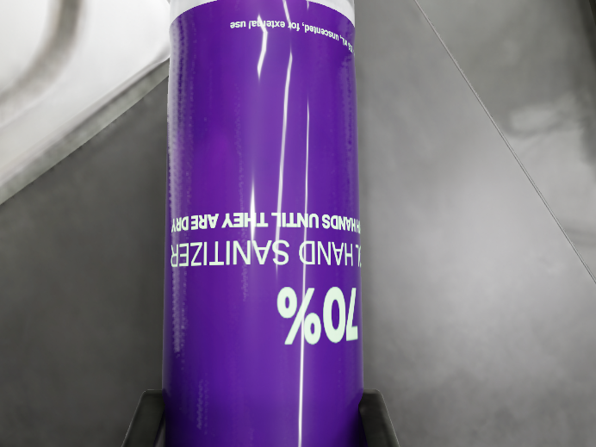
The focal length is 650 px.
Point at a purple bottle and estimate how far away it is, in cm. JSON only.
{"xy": [297, 100], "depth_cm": 14.1}
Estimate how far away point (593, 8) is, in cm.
99.3
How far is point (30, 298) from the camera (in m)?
0.207
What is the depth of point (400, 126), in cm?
20.4
